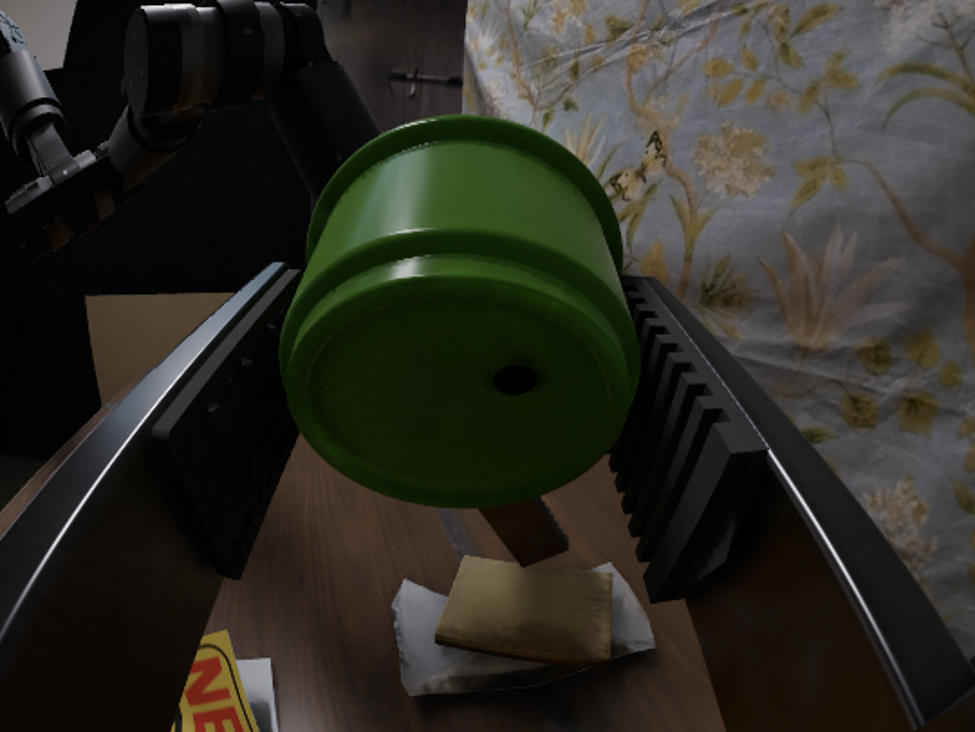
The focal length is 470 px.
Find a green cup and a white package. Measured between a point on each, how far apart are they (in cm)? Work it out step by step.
Green cup: at (490, 288), depth ≈ 3.9 cm
White package: at (472, 675), depth ≈ 20.5 cm
Difference across the image ≈ 20.8 cm
Depth difference = 20.5 − 3.9 = 16.6 cm
Distance = √(difference across the image² + depth difference²) = √(20.8² + 16.6²) = 26.6 cm
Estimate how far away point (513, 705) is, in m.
0.20
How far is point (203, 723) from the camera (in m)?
0.15
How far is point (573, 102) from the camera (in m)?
0.60
